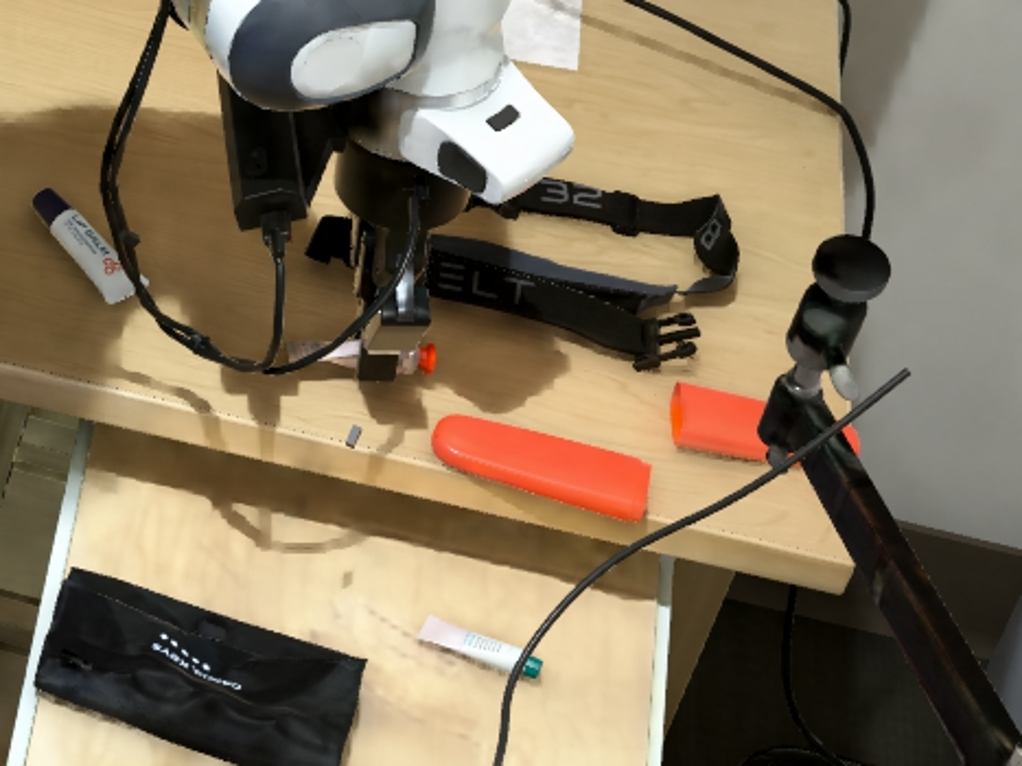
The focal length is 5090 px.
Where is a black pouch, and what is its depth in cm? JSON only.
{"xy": [163, 655], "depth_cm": 269.1}
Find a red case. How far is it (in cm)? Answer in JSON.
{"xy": [524, 458], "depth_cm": 278.9}
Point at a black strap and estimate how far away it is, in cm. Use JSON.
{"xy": [548, 296], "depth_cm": 289.3}
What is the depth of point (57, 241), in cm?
285.6
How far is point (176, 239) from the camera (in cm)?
288.4
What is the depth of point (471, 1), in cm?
261.6
